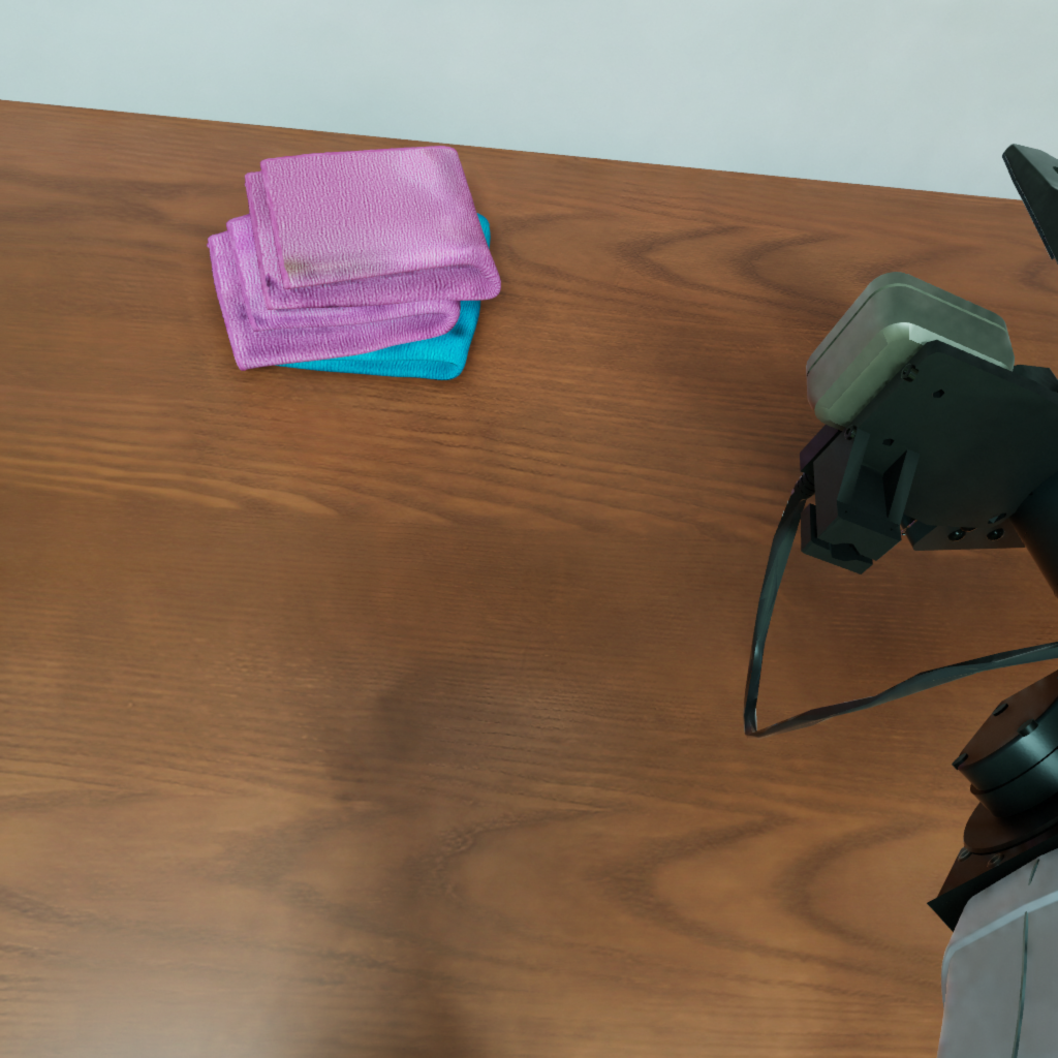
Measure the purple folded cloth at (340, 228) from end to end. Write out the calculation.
Real size: about 15.2 cm
Endpoints: (253, 233), (479, 222)
Size in the image = sqrt((479 - 253)^2 + (233 - 222)^2) = 226 px
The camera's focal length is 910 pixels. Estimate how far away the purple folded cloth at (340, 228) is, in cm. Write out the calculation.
Distance from the camera = focal length * real size / size in the image = 910 * 15.2 / 226 = 61.2 cm
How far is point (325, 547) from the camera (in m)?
0.585
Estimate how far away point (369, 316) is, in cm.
61.4
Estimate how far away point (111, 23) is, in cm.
66.5
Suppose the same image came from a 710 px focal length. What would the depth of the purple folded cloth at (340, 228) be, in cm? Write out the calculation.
Distance from the camera = focal length * real size / size in the image = 710 * 15.2 / 226 = 47.8 cm
